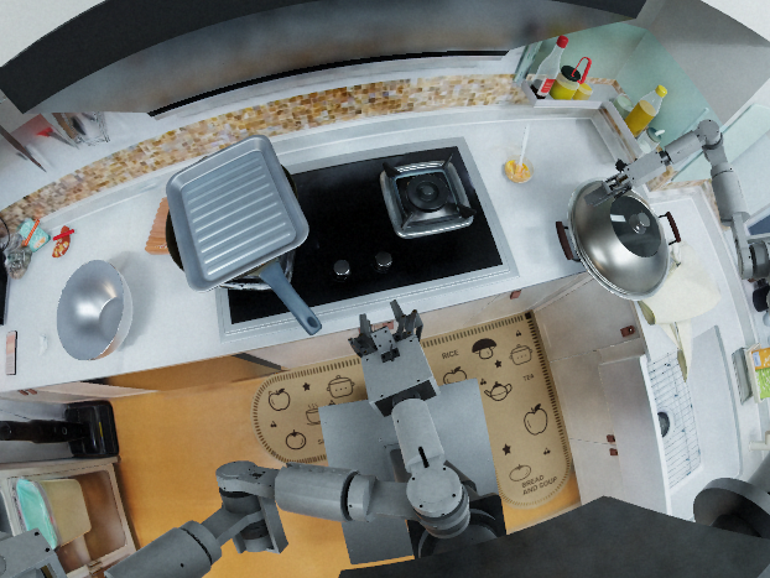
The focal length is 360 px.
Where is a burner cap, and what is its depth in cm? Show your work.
Location: (433, 192)
Endpoints: (406, 193), (447, 193)
Apparent size = 447 - 406 = 41 px
True size ≈ 11.6 cm
Distance from the camera = focal length × true size / apparent size = 360 × 11.6 / 41 = 101.9 cm
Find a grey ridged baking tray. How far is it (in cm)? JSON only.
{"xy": [259, 208], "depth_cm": 77.9}
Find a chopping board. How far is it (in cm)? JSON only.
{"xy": [745, 134], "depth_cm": 66.8}
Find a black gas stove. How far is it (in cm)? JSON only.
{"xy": [343, 199], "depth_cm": 98.6}
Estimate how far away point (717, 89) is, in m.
0.606
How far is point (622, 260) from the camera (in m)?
0.813
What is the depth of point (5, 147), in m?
0.547
